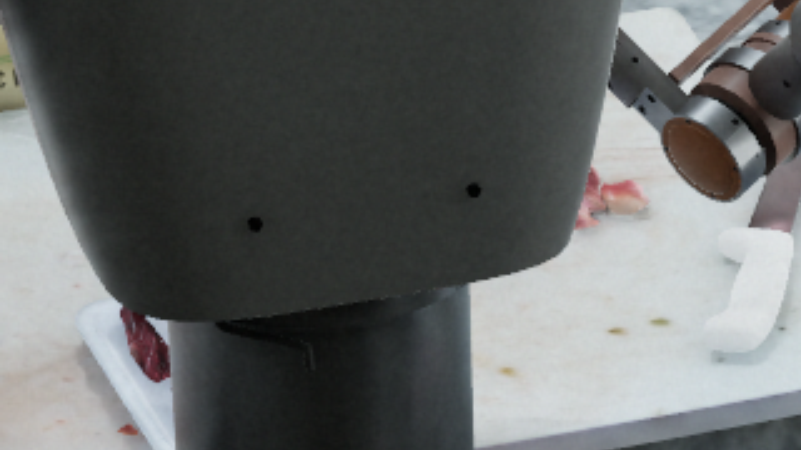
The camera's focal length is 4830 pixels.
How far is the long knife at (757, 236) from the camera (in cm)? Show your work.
True size: about 4.4 cm
Opposite edges: (726, 230), (793, 244)
Size in the image = sqrt((793 - 726)^2 + (244 - 230)^2) = 68 px
Distance = focal length * true size / size in the image = 4830 * 4.4 / 68 = 312.5 cm
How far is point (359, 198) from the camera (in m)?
2.36
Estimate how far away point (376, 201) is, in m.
2.36
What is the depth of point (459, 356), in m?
2.49
